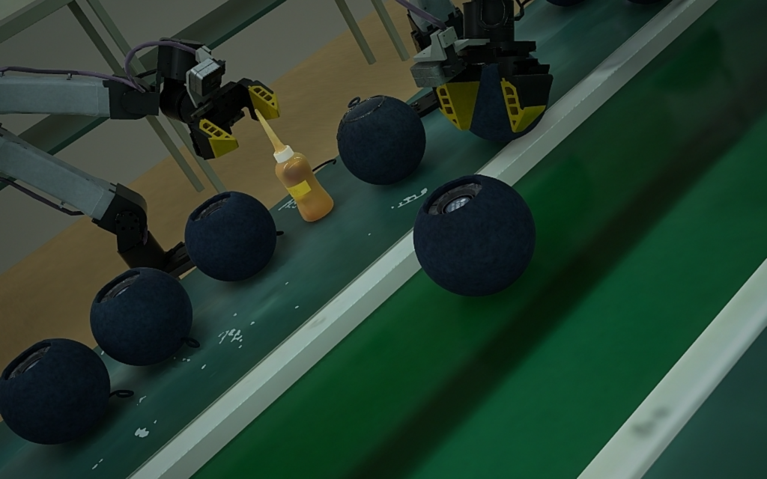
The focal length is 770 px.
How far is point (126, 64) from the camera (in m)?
1.110
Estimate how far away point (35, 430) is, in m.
0.917
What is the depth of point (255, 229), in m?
1.074
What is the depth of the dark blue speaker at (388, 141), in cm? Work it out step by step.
Physical span ≈ 12.9 cm
Edges: (337, 129), (424, 151)
Span in the image = √((424 - 337)² + (151 - 129)²) = 90 px
Depth = focal length × physical span / span in the image = 770 × 12.9 / 90 = 110.4 cm
